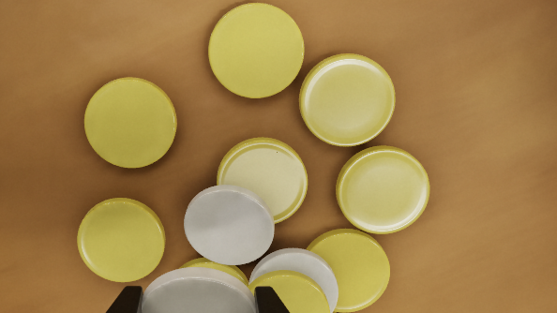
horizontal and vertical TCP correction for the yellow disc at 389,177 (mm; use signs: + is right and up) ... (+59, +9)
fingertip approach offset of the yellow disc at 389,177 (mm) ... 41
